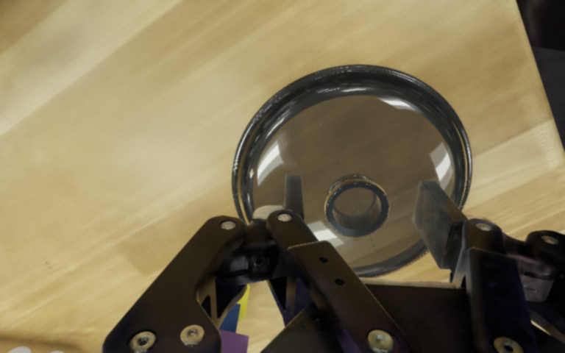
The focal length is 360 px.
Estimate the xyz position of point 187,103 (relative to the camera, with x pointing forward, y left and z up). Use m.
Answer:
(0.176, 0.046, 0.036)

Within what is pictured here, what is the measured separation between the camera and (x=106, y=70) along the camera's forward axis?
17.0 centimetres

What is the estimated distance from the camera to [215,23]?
0.526 ft

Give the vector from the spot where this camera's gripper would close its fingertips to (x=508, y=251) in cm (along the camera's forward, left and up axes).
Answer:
(-5.2, -3.9, -1.7)

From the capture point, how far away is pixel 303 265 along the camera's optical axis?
0.093 metres

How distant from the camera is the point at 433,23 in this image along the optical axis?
0.519 ft

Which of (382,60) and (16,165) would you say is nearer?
(382,60)

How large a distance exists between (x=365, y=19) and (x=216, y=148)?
93 mm

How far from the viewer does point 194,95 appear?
0.570 ft

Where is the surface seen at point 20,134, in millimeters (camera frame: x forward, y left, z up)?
(184, 134, 21)

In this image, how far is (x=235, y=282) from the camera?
12.2 cm

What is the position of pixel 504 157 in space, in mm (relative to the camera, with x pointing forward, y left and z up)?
(183, -112, 10)

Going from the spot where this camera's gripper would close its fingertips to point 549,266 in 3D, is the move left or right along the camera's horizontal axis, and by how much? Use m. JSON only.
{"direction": "right", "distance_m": 0.049}

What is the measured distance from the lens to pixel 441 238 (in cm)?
13.9

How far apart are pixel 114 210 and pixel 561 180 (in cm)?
23.9

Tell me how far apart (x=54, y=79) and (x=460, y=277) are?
19.0cm

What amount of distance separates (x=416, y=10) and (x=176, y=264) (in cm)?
14.1

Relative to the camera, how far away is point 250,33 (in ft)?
0.531

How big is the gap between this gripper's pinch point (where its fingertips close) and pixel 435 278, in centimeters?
8.8

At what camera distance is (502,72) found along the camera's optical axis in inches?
6.53

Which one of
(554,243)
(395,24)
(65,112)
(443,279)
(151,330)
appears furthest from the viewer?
(443,279)

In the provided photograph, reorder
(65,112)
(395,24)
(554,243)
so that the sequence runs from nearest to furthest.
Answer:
(554,243) < (395,24) < (65,112)

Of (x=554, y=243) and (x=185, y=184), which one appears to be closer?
(x=554, y=243)

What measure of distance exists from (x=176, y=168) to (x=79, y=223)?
0.069 meters

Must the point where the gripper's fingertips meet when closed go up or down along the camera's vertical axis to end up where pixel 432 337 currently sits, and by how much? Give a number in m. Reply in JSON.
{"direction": "down", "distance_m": 0.029}

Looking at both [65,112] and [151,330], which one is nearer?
[151,330]

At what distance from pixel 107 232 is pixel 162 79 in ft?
0.317
